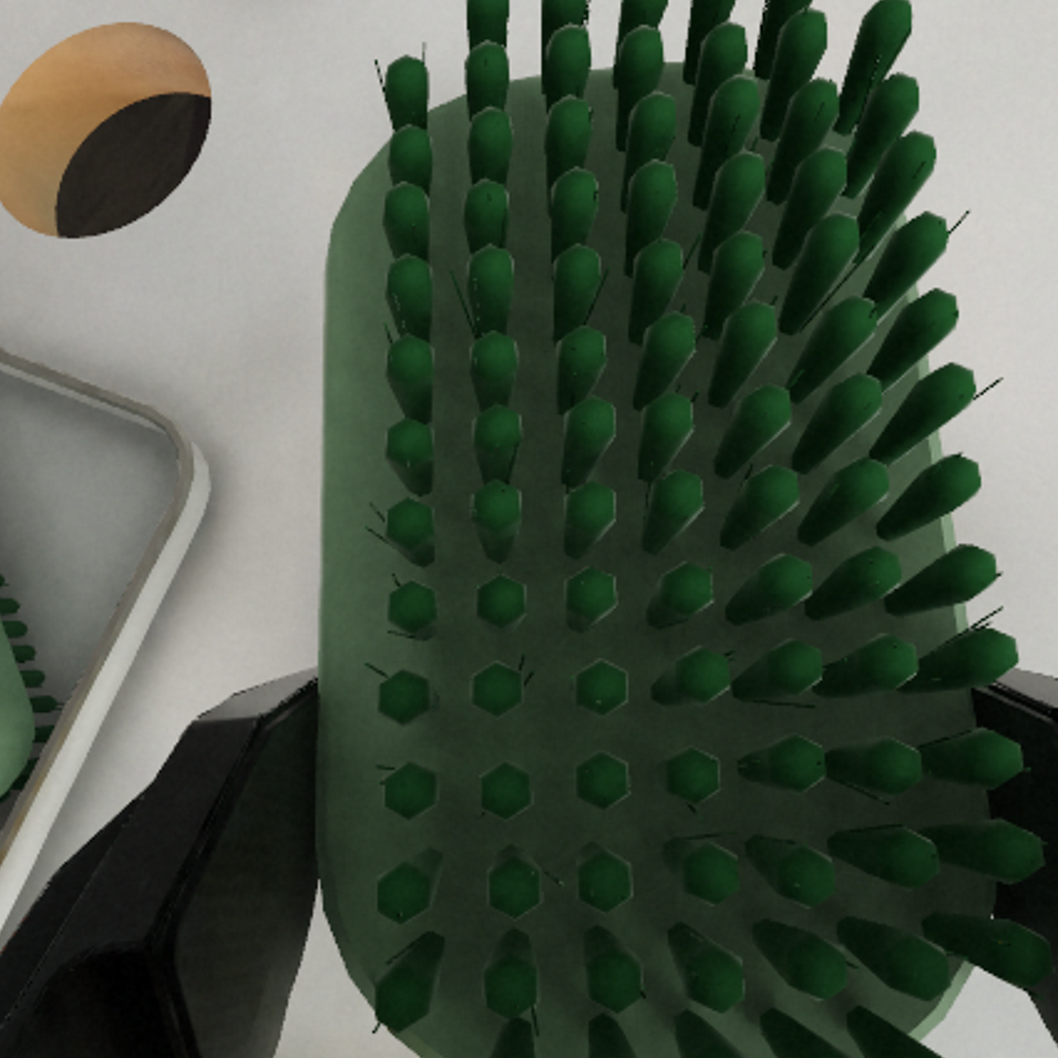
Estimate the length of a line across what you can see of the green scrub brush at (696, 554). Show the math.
Real size ≈ 6.8 cm
Edge pixels: (320, 584), (953, 534)
Apparent size = √((953 − 320)² + (584 − 534)²) = 635 px
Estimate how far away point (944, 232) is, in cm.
8.4
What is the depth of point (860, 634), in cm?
9.5
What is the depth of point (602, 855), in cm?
7.3
